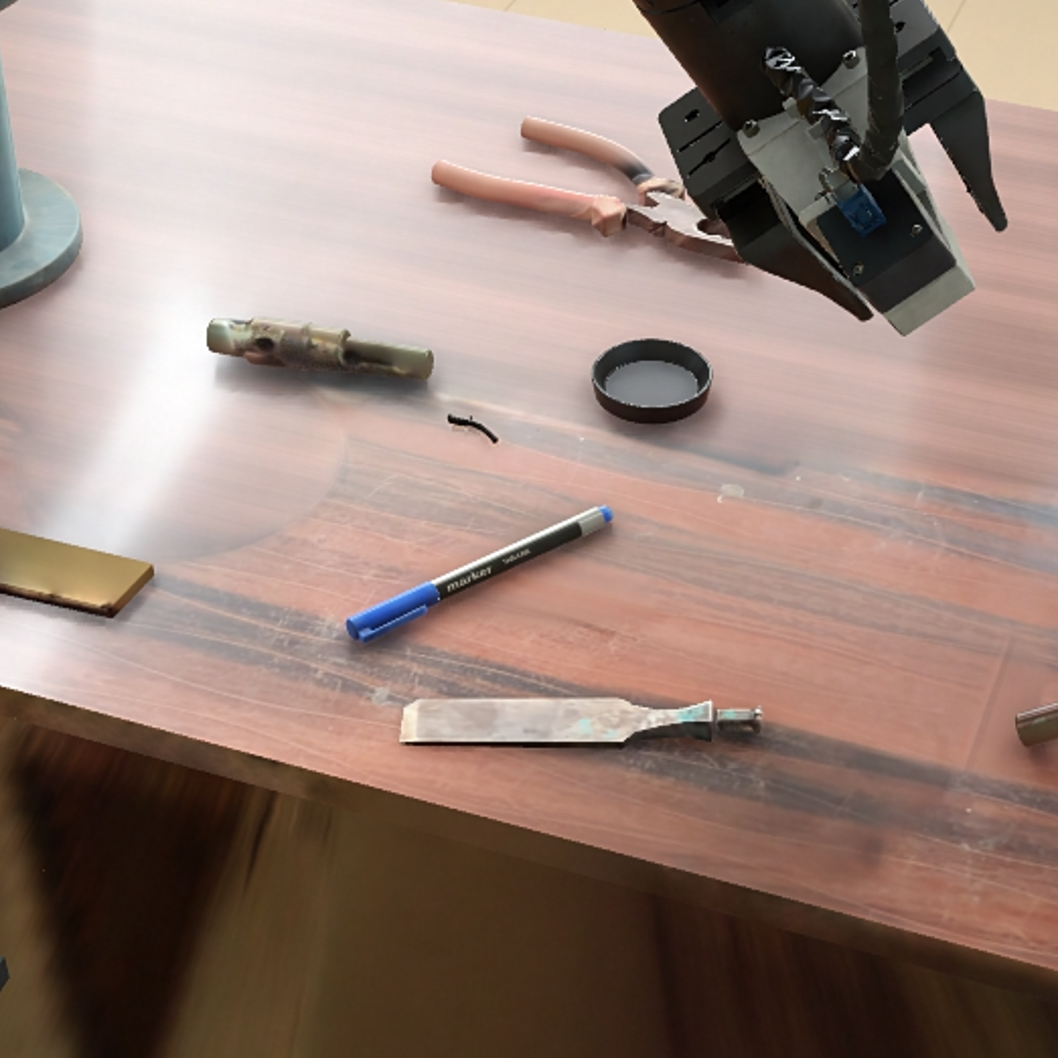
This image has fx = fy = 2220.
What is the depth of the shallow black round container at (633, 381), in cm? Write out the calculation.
Real size ≈ 6.0 cm
Endpoints: (592, 381), (710, 381)
Size in the image = 710 - 592 = 118 px
Distance = focal length * real size / size in the image = 2220 * 6.0 / 118 = 112.9 cm
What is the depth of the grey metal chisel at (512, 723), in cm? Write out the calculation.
Real size ≈ 13.1 cm
Endpoints: (401, 723), (710, 723)
Size in the image = 710 - 401 = 309 px
Distance = focal length * real size / size in the image = 2220 * 13.1 / 309 = 94.1 cm
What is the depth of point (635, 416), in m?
1.115
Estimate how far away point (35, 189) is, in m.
1.253
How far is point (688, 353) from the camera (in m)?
1.152
